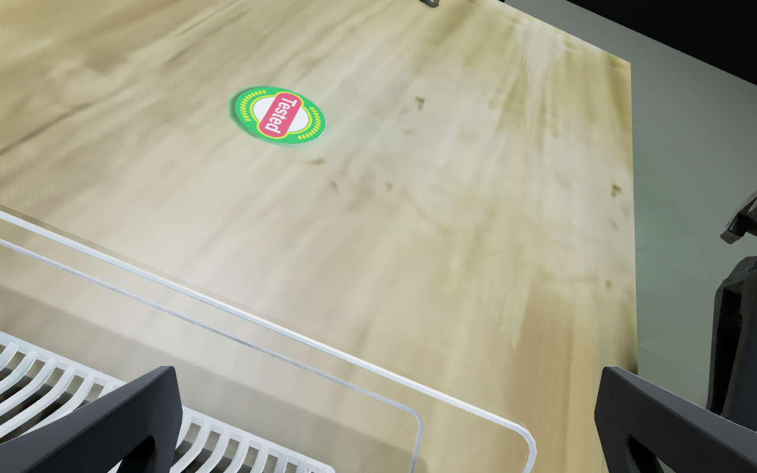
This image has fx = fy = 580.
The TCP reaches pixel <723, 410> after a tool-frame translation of 10.7 cm right, 4.5 cm down and 4.4 cm forward.
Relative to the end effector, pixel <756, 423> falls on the right.
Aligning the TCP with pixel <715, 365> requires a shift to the right.
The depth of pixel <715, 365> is 20.6 cm.
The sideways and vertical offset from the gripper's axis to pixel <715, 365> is 11.8 cm right and 4.6 cm down.
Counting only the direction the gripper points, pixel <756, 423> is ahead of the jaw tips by 3.4 cm.
